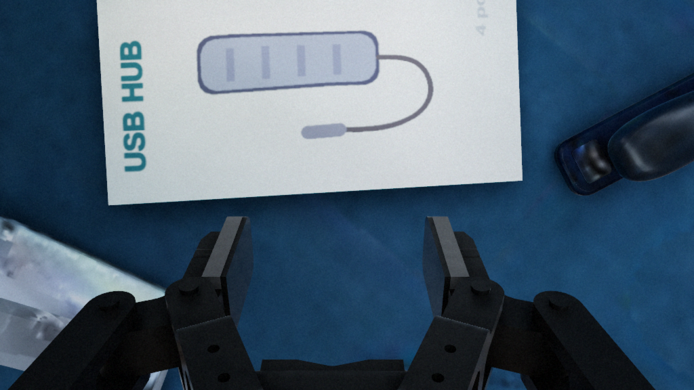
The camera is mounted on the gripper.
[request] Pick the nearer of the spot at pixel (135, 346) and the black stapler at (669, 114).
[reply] spot at pixel (135, 346)
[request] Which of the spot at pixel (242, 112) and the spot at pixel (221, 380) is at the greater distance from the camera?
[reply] spot at pixel (242, 112)
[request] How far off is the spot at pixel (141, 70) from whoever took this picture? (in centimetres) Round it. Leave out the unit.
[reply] 26
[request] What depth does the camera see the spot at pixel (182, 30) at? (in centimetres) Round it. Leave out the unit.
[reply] 26
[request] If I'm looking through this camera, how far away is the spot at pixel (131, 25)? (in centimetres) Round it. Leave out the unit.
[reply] 26
